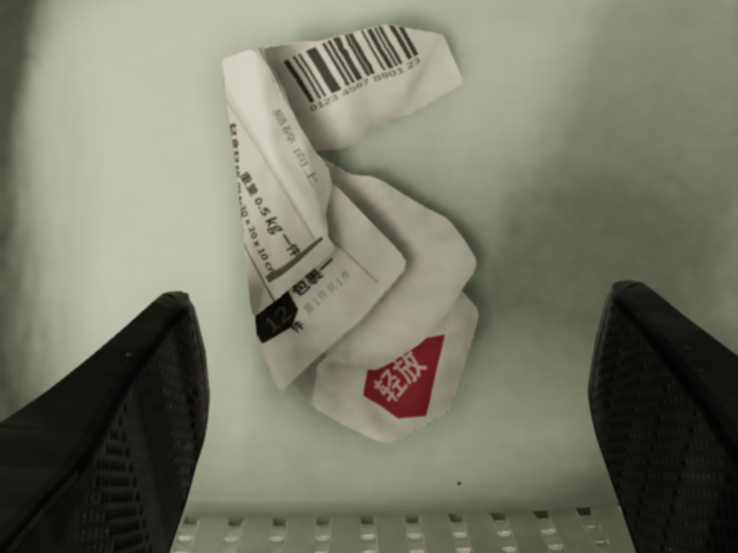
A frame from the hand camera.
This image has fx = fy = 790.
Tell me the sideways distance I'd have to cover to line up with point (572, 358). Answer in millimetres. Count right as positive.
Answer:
40
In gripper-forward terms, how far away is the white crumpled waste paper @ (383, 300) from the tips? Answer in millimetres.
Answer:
35
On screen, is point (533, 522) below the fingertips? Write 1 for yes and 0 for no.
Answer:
1
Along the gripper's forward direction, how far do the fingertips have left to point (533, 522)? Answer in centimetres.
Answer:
2.9
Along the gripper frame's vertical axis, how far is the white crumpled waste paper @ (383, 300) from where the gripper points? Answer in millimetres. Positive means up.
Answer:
-15
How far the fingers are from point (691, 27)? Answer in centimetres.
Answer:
9.7
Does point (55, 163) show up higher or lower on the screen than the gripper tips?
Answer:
higher
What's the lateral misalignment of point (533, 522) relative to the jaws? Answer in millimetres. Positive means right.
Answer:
32
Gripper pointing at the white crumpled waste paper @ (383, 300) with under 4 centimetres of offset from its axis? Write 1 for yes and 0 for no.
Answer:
1
